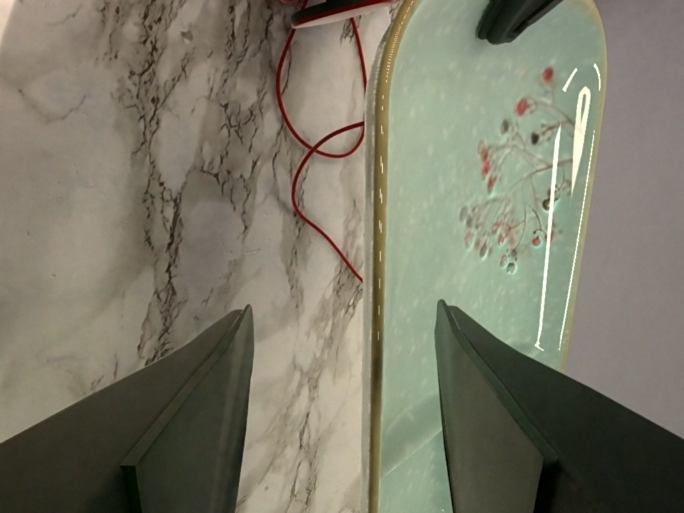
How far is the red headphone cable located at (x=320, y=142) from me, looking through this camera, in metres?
approximately 0.31 m
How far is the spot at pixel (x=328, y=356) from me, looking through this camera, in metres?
approximately 0.41 m
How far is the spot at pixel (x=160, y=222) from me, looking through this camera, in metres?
approximately 0.29 m
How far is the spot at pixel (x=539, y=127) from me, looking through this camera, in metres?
approximately 0.20 m
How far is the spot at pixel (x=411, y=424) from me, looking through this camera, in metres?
approximately 0.18 m
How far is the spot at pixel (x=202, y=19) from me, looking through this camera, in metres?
approximately 0.29 m
